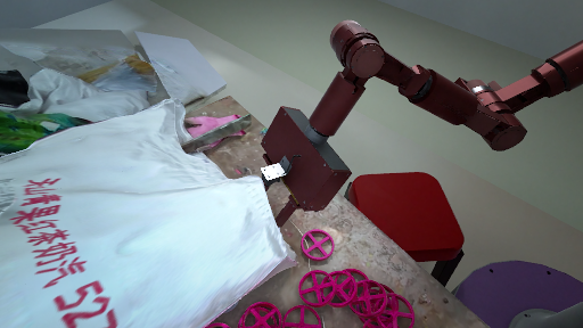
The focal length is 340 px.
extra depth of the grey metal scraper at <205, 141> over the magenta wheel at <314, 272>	18.8 centimetres
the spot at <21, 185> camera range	58.7 centimetres
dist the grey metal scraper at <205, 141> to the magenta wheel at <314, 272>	39.5 centimetres
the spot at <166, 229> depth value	48.6 centimetres
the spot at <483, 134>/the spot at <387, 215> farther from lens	The spot at <387, 215>
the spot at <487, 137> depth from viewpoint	62.9 centimetres
